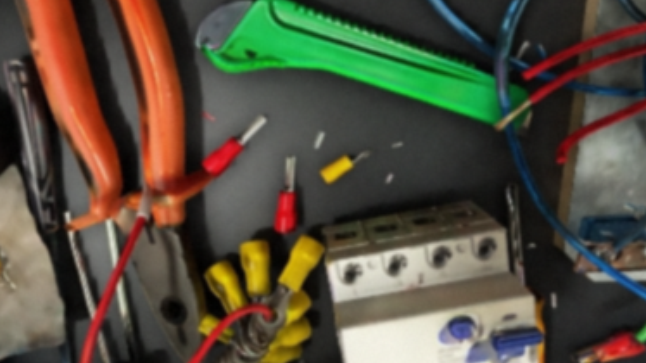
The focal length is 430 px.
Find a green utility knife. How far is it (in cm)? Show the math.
Position in the image: (427, 76)
Edge pixels: (233, 29), (495, 82)
Size in the image = √((495 − 233)² + (82 − 29)²) = 267 px
True size ≈ 11.9 cm
Depth = focal length × true size ÷ size in the image = 430 × 11.9 ÷ 267 = 19.2 cm
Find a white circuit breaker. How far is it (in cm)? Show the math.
Position in the image: (468, 329)
Edge pixels: (337, 328), (533, 296)
Size in the image = √((533 − 337)² + (328 − 296)²) = 199 px
True size ≈ 7.4 cm
Depth = focal length × true size ÷ size in the image = 430 × 7.4 ÷ 199 = 16.0 cm
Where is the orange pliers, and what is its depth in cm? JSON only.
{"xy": [161, 135], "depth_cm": 19.1}
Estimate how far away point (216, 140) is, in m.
0.214
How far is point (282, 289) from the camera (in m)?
0.207
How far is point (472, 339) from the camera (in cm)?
16.5
